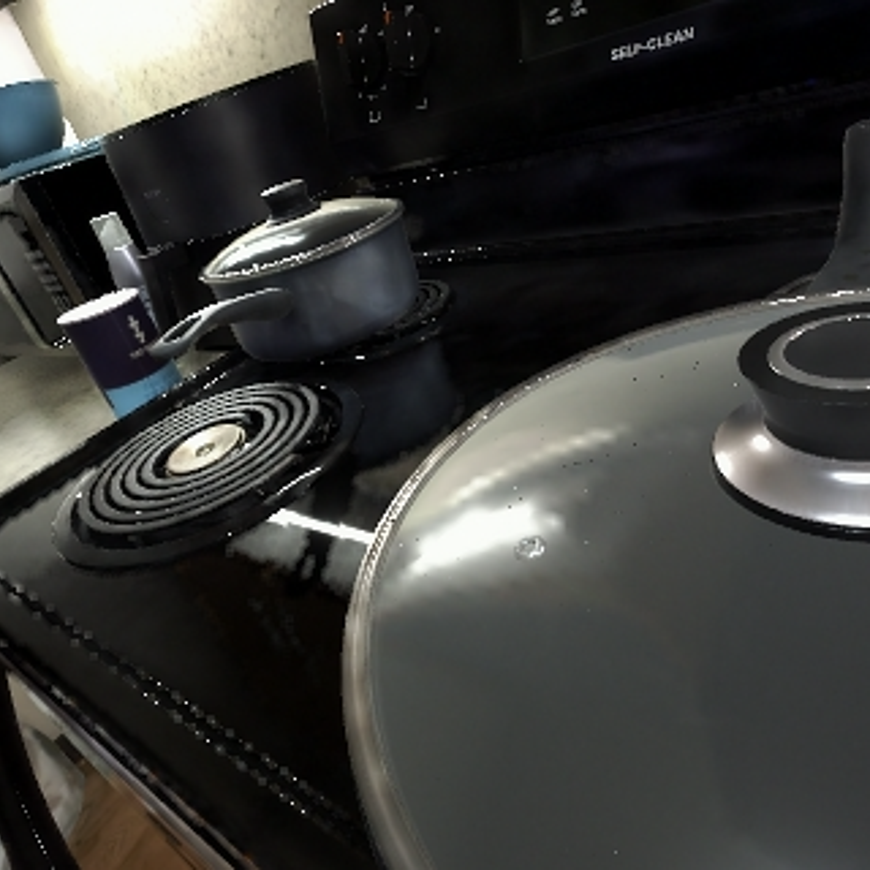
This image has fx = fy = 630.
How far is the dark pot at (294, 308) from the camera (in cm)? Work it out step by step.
Real span ≈ 7.6 cm
Edges: (271, 272), (303, 358)
Apparent span = √((303 − 271)² + (358 − 272)²) = 92 px
Depth = focal length × real span / apparent span = 630 × 7.6 / 92 = 52.0 cm
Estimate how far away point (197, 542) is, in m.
0.38
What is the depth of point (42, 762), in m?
1.23
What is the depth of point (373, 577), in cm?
18.6
